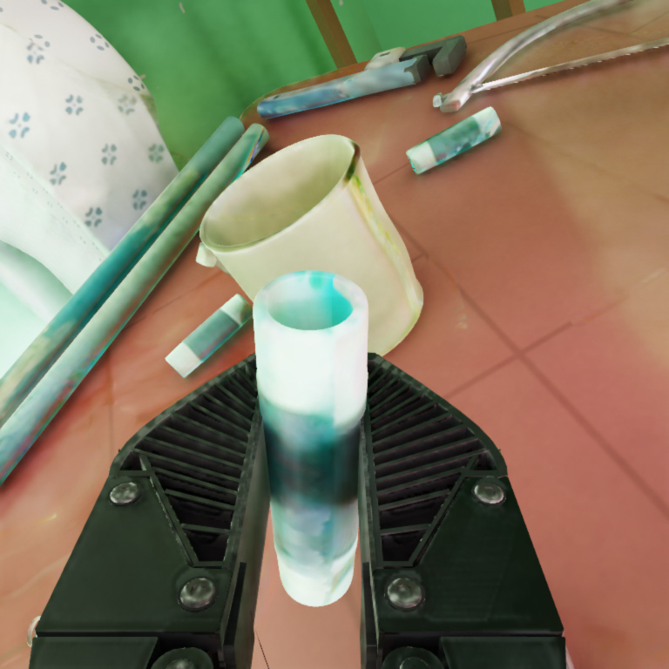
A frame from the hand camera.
Compared with the fingertips, the short pipe @ <233, 321> sits off to the side by 6.7cm left.
